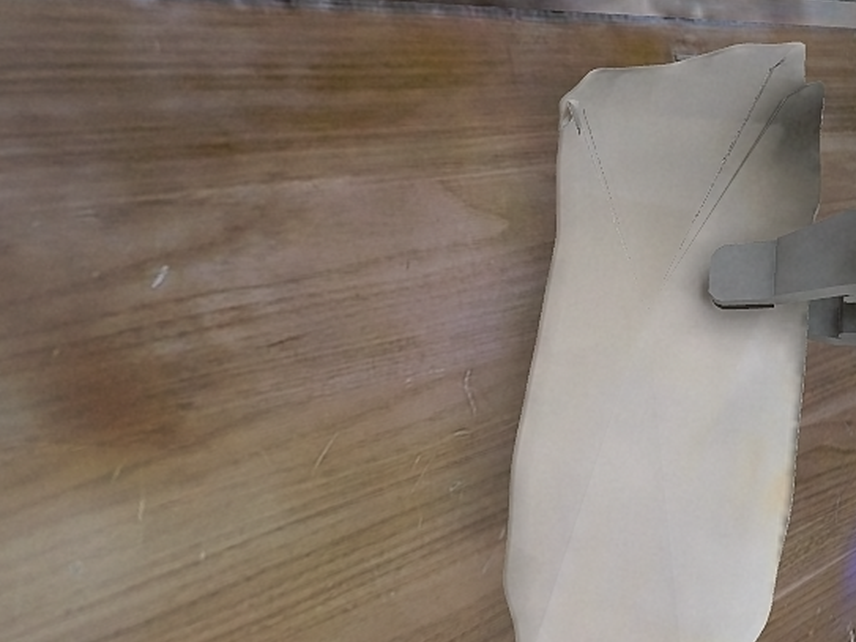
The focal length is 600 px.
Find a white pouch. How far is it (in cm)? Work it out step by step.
Pixel: (727, 138)
Opposite edges: (533, 357), (803, 383)
Size in pixels = √((803 − 533)² + (383 − 357)²) = 271 px
True size ≈ 8.6 cm
Distance = focal length × true size / size in pixels = 600 × 8.6 / 271 = 19.0 cm
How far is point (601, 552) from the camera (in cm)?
19.4
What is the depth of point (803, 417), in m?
0.400
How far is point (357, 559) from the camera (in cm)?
25.3
